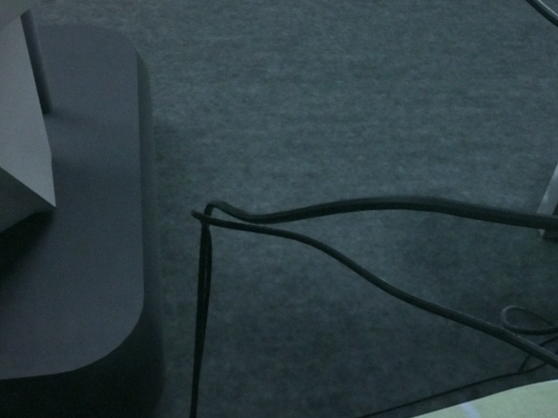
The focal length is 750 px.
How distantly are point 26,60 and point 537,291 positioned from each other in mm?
786

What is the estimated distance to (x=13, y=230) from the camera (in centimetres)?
92.1

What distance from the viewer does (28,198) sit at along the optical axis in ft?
2.786

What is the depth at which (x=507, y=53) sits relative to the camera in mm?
1604

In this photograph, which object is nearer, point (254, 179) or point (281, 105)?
point (254, 179)

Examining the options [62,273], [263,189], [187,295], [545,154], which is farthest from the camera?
[545,154]

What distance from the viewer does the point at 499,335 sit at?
236 millimetres

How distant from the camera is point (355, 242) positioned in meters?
1.189

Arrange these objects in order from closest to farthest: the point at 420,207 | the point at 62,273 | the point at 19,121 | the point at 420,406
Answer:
the point at 420,207 < the point at 19,121 < the point at 62,273 < the point at 420,406

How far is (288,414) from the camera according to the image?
974 millimetres

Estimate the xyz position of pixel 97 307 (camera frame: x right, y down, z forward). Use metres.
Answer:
(-0.197, 0.107, 0.847)

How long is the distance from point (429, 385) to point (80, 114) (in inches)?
24.00

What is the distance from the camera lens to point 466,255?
46.42 inches

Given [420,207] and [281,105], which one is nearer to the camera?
[420,207]

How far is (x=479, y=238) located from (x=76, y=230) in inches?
24.91

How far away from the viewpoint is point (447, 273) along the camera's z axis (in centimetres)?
115.1

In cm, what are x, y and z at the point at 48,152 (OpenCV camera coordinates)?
(-28.7, -7.1, 96.4)

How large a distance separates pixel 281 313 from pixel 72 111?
1.352 ft

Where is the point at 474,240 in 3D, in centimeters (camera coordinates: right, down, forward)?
(31.6, 5.1, 120.3)

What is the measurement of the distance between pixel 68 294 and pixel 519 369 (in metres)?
0.603

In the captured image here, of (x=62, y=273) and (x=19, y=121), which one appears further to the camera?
(x=62, y=273)

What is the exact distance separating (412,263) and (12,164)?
2.099 ft

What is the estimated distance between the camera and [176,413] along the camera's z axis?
3.184 ft
